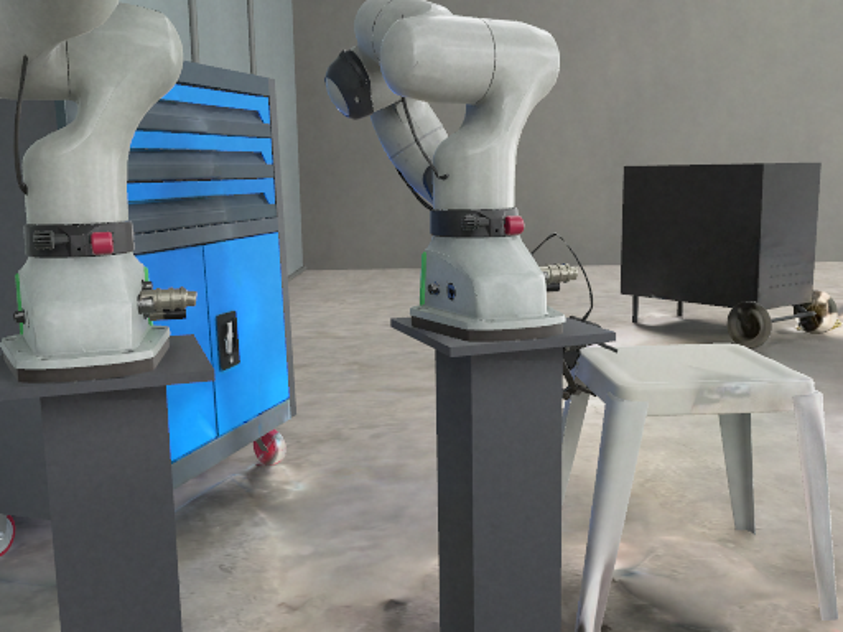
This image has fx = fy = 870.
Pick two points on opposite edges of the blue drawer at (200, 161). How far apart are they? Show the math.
Actual size ~ 9.5 cm
Edges: (200, 134), (200, 179)
Size in the image = 179 - 134 = 45 px
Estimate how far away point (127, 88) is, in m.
0.97
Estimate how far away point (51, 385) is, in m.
0.89
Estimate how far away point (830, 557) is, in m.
1.46
